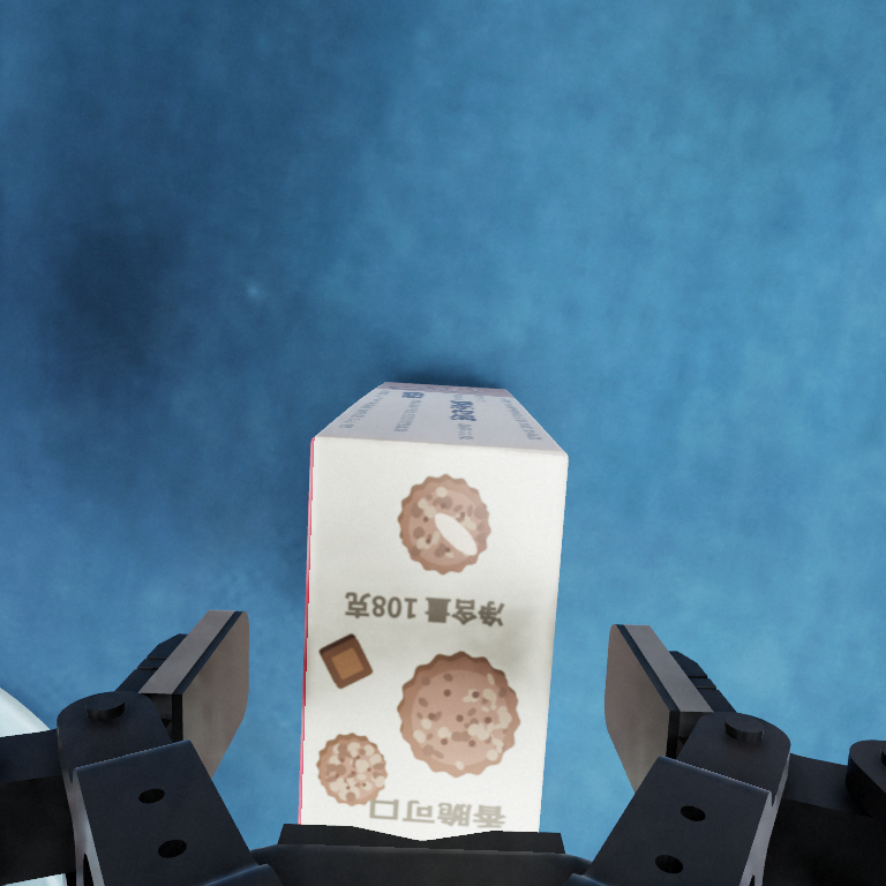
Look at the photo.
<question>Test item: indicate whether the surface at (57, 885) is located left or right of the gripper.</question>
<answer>left</answer>
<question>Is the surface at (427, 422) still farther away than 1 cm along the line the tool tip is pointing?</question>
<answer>yes</answer>
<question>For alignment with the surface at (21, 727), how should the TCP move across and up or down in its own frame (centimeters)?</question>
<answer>16.6 cm left and 9.1 cm down</answer>
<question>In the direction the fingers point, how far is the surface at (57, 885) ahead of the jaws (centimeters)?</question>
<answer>12.3 cm</answer>
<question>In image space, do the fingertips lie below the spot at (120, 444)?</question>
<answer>yes</answer>
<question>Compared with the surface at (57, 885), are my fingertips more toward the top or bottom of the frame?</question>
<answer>top</answer>
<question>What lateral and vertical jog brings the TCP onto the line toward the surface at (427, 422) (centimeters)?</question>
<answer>0.0 cm left and 4.6 cm up</answer>
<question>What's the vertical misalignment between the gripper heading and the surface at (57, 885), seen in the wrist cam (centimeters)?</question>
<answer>14.9 cm down</answer>
